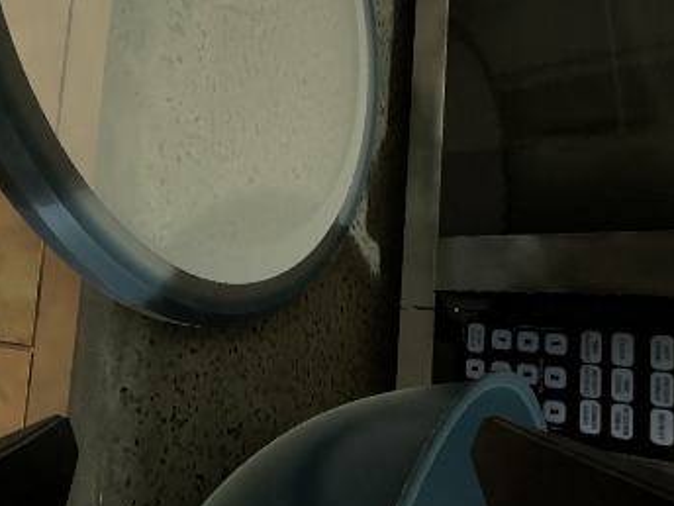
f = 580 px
In this photo, does point column 577, row 134 lie less than 200 mm from the point the shot was taken from?
[a] Yes
[b] No

[b] No

Find the depth of point column 459, row 354.
[a] 381 mm
[b] 1685 mm
[c] 181 mm
[d] 802 mm

[a] 381 mm

How much distance separates the camera from point column 443, row 485?
[a] 157 mm
[b] 1620 mm
[c] 745 mm
[d] 342 mm

[d] 342 mm

distance from point column 577, row 134 to point column 292, row 350?
[a] 125 mm
[b] 350 mm
[c] 210 mm

[c] 210 mm

is the camera less than 500 mm away from point column 292, row 350
[a] No
[b] Yes

[b] Yes

